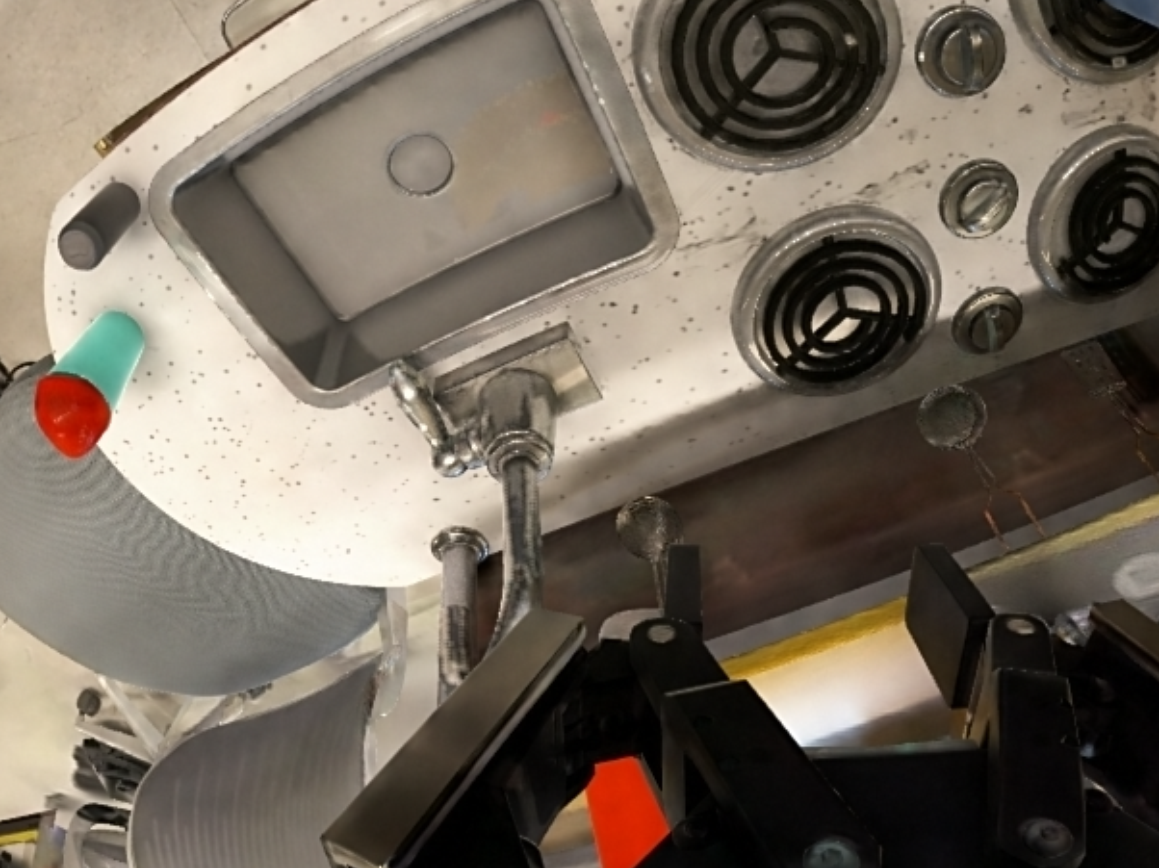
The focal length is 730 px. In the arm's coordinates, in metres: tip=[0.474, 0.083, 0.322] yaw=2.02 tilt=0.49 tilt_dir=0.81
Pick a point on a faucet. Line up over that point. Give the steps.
Faucet: pixel (526, 568)
Where the gripper would land: (647, 157)
Gap right in the image ≈ -0.081 m
Gap up in the image ≈ -0.125 m
Image right, in the arm's axes = (cos(yaw), sin(yaw)) = (cos(2.02), sin(2.02)) = (-0.434, 0.901)
Image up, in the arm's axes = (-sin(yaw), cos(yaw)) = (-0.901, -0.434)
Move = gap right · image right + gap up · image up = -0.081 · (-0.434, 0.901) + (-0.125) · (-0.901, -0.434) = (0.148, -0.019) m
Target = tip + move = (0.474, 0.083) + (0.148, -0.019) = (0.622, 0.064) m
Length of the move = √(0.148² + (-0.019)²) = 0.149 m
Lined up before the move (within 0.02 m)? 0.149 ≥ 0.02, so no
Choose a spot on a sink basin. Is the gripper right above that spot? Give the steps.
Sink basin: pixel (376, 176)
Where the gripper would land: (647, 157)
Gap right in the image ≈ -0.153 m
Gap up in the image ≈ -0.013 m
Image right, in the arm's axes = (cos(yaw), sin(yaw)) = (cos(2.02), sin(2.02)) = (-0.434, 0.901)
Image up, in the arm's axes = (-sin(yaw), cos(yaw)) = (-0.901, -0.434)
Move = gap right · image right + gap up · image up = -0.153 · (-0.434, 0.901) + (-0.013) · (-0.901, -0.434) = (0.078, -0.132) m
Target = tip + move = (0.474, 0.083) + (0.078, -0.132) = (0.552, -0.049) m
Length of the move = √(0.078² + (-0.132)²) = 0.153 m
Lined up (within 0.02 m)? 0.153 ≥ 0.02, so no
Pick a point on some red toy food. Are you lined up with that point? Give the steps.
Red toy food: pixel (68, 403)
Where the gripper would land: (647, 157)
Gap right in the image ≈ -0.311 m
Gap up in the image ≈ -0.032 m
Image right, in the arm's axes = (cos(yaw), sin(yaw)) = (cos(2.02), sin(2.02)) = (-0.434, 0.901)
Image up, in the arm's axes = (-sin(yaw), cos(yaw)) = (-0.901, -0.434)
Move = gap right · image right + gap up · image up = -0.311 · (-0.434, 0.901) + (-0.032) · (-0.901, -0.434) = (0.164, -0.266) m
Target = tip + move = (0.474, 0.083) + (0.164, -0.266) = (0.638, -0.183) m
Length of the move = √(0.164² + (-0.266)²) = 0.312 m
Lined up (within 0.02 m)? 0.312 ≥ 0.02, so no
